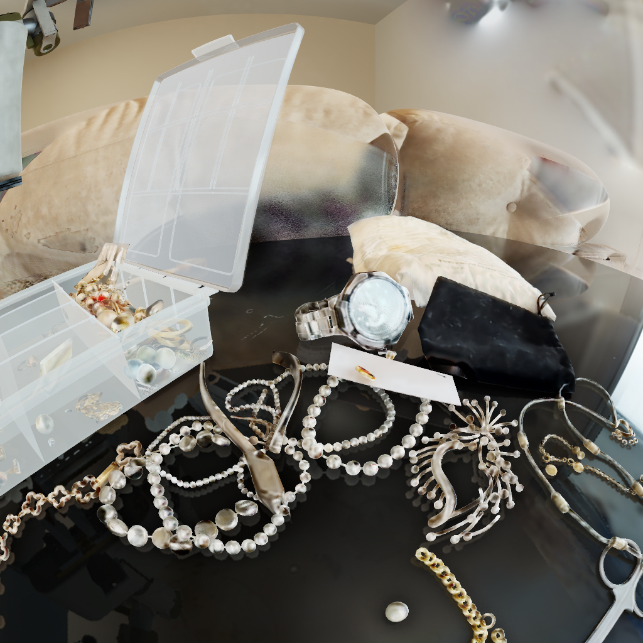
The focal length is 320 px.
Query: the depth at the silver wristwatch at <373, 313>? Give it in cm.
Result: 19.4 centimetres
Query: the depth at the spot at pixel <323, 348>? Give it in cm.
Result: 20.8 centimetres
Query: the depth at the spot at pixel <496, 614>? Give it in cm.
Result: 6.2 centimetres
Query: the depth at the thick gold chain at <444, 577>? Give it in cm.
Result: 7.7 centimetres
